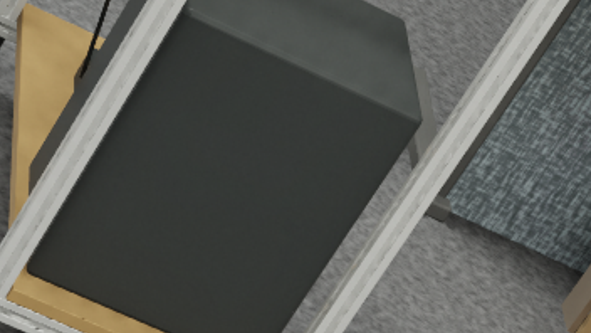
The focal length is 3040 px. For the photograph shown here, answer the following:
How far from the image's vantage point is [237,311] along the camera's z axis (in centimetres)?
237.1

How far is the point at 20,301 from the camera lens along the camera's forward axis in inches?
91.53

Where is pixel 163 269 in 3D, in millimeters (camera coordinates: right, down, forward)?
(-102, 80, 2347)

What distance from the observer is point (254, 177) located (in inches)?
90.87

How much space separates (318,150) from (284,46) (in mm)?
88

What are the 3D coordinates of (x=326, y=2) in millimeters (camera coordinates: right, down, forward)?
(24, -127, 2371)

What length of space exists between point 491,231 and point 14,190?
73.6cm

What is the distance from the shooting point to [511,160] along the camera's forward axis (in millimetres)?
2991

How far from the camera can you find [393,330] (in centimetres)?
277.4

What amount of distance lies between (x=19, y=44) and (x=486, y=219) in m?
0.591

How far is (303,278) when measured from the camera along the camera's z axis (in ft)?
7.738

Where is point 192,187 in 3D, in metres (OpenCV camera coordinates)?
(-0.078, 0.016, 2.310)

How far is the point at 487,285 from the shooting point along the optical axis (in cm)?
294.6

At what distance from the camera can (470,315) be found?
113.26 inches

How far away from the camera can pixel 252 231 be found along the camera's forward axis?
233.3 centimetres
